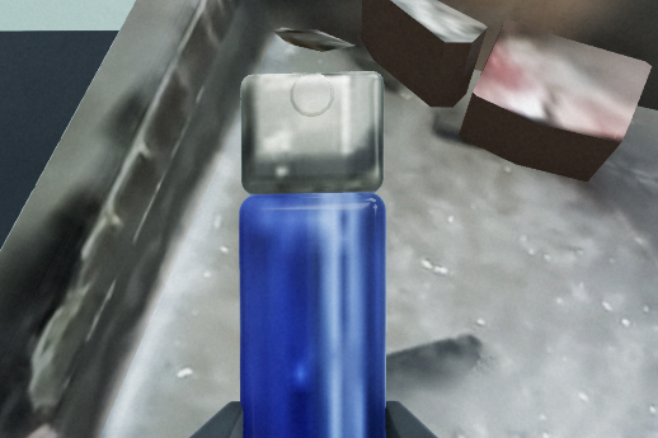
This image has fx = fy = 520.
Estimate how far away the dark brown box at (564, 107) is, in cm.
17.0
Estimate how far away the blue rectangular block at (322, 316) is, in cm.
8.2
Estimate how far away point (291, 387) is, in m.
0.083
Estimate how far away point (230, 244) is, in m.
0.196
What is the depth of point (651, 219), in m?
0.189
